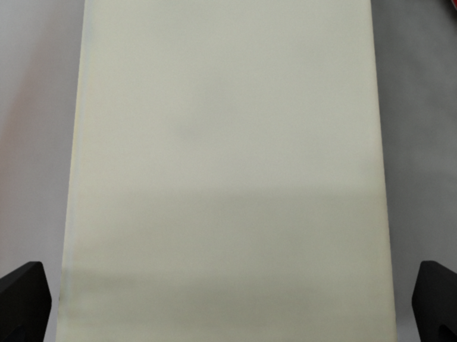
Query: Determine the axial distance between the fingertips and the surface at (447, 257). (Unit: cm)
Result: 6 cm.
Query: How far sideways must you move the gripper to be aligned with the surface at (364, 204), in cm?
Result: Right by 3 cm.
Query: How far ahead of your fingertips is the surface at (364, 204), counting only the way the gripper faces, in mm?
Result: 6 mm.
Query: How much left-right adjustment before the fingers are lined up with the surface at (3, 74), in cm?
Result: Left by 10 cm.
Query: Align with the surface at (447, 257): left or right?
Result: Right.
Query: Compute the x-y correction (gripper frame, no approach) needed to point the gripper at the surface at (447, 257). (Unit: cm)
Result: Right by 9 cm; down by 5 cm.
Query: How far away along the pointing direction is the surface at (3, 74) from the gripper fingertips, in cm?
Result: 12 cm.
